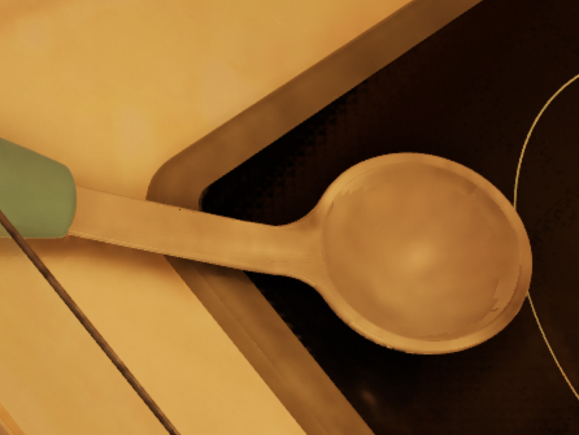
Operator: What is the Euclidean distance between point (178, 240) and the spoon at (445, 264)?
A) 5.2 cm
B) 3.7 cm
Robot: A
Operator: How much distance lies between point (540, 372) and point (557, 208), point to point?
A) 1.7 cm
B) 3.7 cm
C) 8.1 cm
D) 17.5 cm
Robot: B
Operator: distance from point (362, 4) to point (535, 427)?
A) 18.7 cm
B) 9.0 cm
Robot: B
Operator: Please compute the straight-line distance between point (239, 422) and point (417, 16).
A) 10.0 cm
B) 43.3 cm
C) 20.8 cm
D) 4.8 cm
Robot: A
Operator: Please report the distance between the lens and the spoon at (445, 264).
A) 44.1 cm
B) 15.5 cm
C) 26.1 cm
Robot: A
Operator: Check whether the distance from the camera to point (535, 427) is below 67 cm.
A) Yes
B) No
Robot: A
